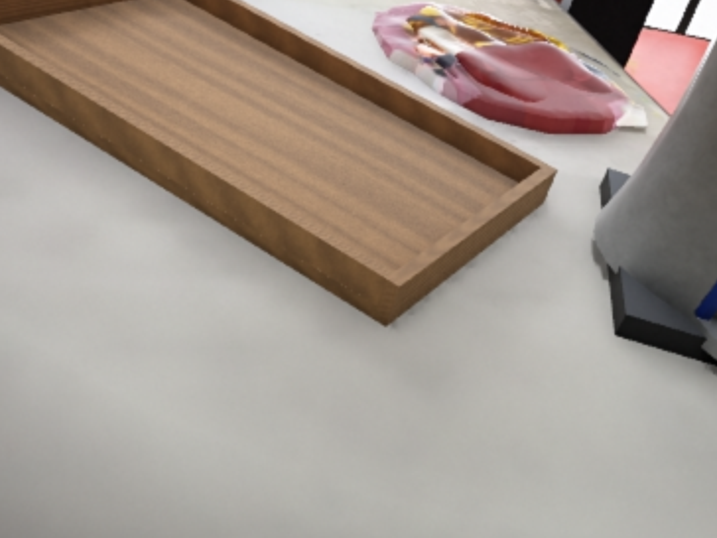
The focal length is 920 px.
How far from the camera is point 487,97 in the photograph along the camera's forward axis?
0.66 meters

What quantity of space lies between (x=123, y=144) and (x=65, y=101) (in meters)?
0.04

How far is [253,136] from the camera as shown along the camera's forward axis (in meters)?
0.54

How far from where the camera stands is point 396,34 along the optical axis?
0.73m

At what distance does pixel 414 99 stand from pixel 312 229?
18.6cm

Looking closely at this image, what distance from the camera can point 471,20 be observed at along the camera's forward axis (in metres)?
0.80

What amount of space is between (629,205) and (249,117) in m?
0.23

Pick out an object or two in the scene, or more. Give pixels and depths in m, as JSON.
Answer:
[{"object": "colourful crumpled sheet", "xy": [436, 38], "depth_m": 0.729}, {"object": "wooden tray wall", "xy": [310, 56], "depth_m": 0.633}]

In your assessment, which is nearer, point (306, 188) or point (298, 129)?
point (306, 188)

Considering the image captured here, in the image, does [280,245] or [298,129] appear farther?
[298,129]

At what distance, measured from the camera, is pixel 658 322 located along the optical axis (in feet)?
1.55

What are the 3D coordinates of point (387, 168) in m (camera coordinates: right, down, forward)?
(0.017, -0.060, 0.551)

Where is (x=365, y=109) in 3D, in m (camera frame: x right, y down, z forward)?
(0.005, -0.104, 0.608)

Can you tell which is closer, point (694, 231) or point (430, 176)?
point (694, 231)

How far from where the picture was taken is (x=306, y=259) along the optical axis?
453 millimetres

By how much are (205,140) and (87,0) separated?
167 mm

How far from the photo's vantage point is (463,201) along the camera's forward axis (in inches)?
21.32

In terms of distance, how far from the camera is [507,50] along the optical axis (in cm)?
74.4
